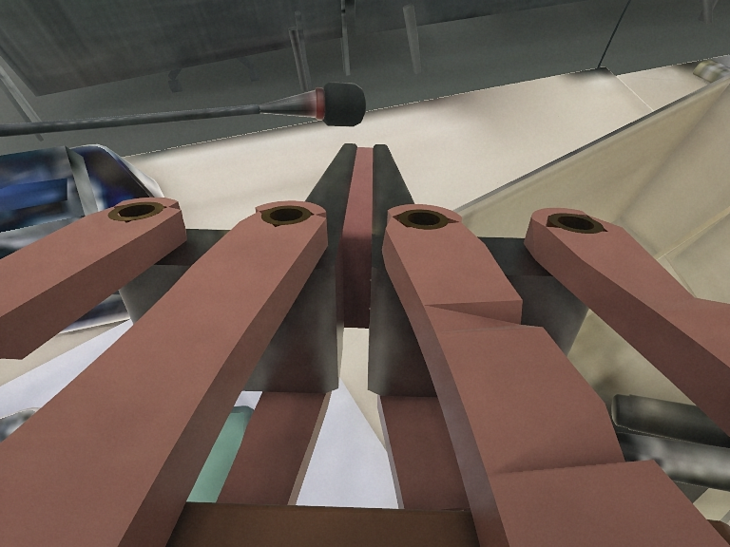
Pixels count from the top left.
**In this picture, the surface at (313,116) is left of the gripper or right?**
My answer: left.

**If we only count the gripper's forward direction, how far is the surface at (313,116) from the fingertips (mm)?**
169 millimeters in the pointing direction.

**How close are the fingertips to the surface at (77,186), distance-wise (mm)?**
About 258 millimeters.

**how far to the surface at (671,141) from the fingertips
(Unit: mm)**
I estimate 247 millimeters.

